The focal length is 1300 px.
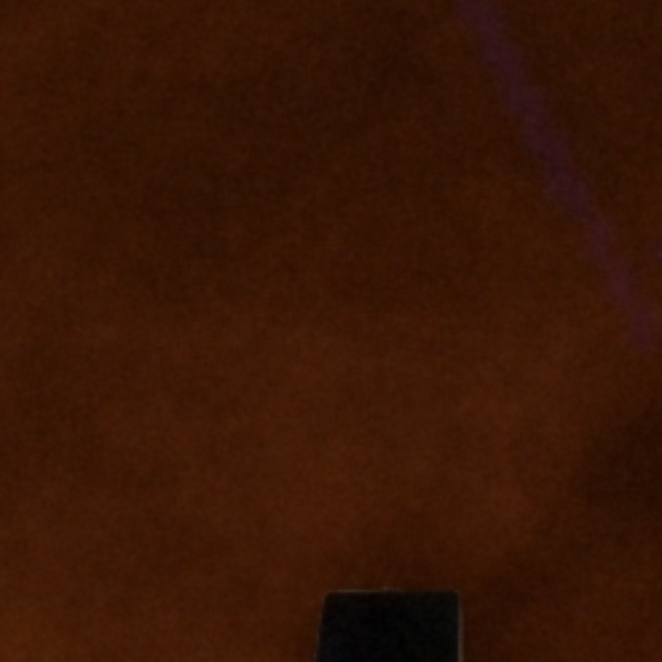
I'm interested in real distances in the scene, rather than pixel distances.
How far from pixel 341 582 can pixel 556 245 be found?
44mm

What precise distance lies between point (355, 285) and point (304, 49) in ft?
0.106

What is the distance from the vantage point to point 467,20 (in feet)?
0.517

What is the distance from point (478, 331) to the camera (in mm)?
142

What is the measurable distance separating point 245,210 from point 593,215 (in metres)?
0.040

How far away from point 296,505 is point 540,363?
30 millimetres

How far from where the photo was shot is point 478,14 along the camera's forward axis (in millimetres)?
158

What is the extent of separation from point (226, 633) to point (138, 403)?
2.7cm

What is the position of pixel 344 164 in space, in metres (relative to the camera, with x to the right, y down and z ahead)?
(0.002, -0.019, 0.151)

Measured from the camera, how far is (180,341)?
0.145 meters

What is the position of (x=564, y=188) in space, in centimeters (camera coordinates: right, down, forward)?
(2.7, -1.6, 14.8)

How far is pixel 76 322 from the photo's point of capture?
14.7 cm

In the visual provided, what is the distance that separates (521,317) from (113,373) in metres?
0.045

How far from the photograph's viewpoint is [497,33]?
0.157m

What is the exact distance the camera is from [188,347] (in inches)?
5.68

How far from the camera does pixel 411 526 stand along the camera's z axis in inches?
5.28

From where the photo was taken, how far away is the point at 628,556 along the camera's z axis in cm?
13.1

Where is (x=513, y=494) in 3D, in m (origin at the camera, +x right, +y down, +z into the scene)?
(0.019, 0.017, 0.134)
